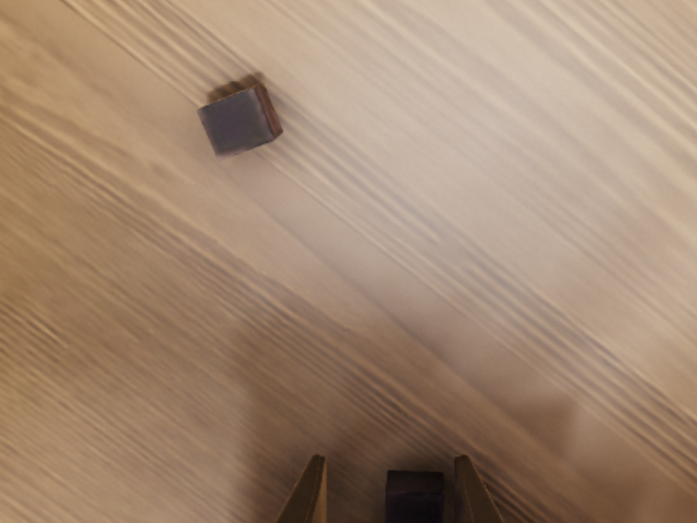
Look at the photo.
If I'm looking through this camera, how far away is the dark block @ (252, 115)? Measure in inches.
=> That's 7.0 inches.
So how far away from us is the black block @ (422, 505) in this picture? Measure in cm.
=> I'd estimate 19.6 centimeters.
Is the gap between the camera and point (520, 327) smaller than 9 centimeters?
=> No
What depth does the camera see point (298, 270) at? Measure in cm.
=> The depth is 19.5 centimeters.
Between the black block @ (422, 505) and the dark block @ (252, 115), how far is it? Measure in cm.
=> I get 8.6 centimeters.
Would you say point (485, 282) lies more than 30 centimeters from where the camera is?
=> No
